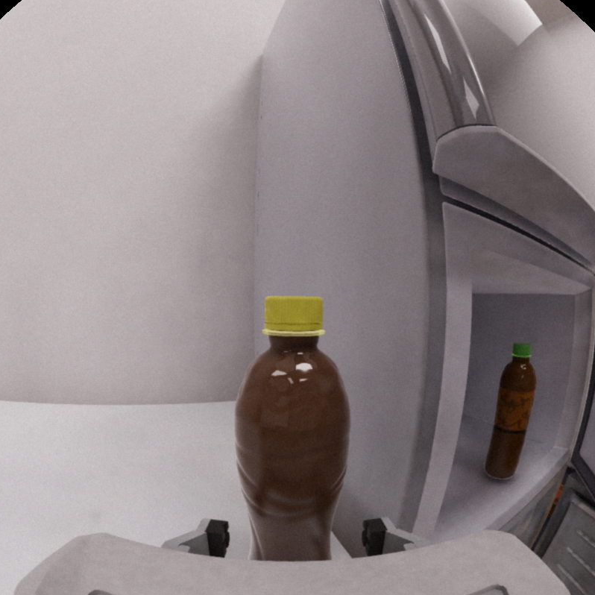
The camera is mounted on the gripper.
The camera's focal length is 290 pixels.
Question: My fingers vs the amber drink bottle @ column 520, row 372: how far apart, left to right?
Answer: Right by 32.4 cm.

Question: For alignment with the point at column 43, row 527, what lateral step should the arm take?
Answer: Left by 25.3 cm.

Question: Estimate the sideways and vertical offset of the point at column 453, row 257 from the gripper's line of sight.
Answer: Right by 10.9 cm and up by 16.9 cm.

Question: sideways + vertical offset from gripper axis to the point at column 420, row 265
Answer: Right by 8.0 cm and up by 16.0 cm.

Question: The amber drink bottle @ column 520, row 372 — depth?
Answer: About 32.2 cm.

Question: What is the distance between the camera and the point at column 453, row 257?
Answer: About 17.5 cm.

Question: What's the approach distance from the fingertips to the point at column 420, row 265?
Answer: About 1.4 cm.

